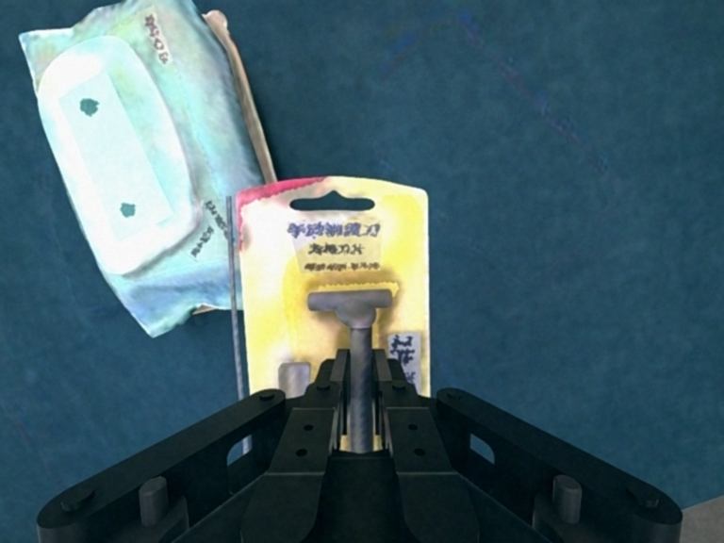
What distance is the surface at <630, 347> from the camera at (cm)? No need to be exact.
That's 28 centimeters.
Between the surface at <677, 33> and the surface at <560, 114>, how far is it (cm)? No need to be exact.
Roughly 11 centimeters.
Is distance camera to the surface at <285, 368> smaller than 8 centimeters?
No
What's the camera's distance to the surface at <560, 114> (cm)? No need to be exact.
Depth: 25 centimeters.
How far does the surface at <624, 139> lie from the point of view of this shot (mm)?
Around 256 millimeters.
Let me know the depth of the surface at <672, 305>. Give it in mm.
I'd say 273 millimeters.
